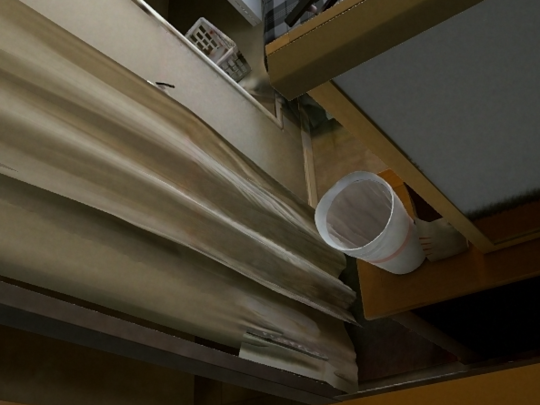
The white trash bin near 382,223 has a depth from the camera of 1.77m.
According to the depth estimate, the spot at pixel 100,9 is 2.18m from the camera.
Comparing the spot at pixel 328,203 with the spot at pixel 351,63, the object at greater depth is the spot at pixel 328,203.
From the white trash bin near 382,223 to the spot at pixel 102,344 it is 0.95m.
